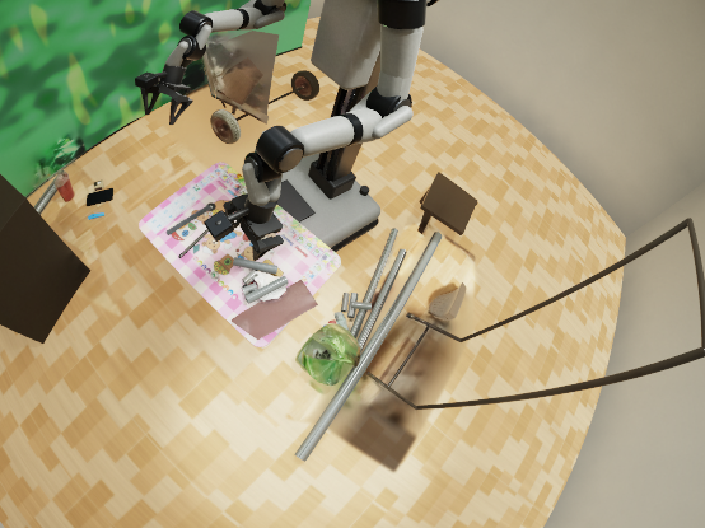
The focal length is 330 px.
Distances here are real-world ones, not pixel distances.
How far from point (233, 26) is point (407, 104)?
1.649ft

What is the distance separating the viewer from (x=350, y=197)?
1369 millimetres

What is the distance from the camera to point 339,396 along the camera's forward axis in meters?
1.149

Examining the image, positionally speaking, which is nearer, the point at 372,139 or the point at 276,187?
the point at 276,187

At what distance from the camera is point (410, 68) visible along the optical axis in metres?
0.548

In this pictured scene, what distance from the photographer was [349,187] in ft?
4.452

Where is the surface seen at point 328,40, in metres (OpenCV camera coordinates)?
(-0.050, -0.568, 0.694)

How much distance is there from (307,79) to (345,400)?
169.5cm

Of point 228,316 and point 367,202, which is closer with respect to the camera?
point 228,316

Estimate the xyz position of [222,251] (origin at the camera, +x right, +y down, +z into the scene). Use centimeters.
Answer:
(-41.8, -4.2, 99.3)

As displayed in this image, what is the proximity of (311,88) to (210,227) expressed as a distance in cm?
157.3

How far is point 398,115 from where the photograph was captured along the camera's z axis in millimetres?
609

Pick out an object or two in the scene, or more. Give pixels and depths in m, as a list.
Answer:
- hand cart (225, 52): 1.497 m
- long grey pipe (369, 328): 1.305 m
- green plastic bag (331, 331): 1.145 m
- reddish-brown sheet (298, 300): 0.993 m
- low stool (442, 195): 1.452 m

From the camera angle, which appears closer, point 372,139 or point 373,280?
point 372,139

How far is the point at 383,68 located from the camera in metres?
0.560

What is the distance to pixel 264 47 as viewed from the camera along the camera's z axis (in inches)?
62.30

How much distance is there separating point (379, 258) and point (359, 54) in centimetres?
94.6

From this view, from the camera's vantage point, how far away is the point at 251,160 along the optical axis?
519mm
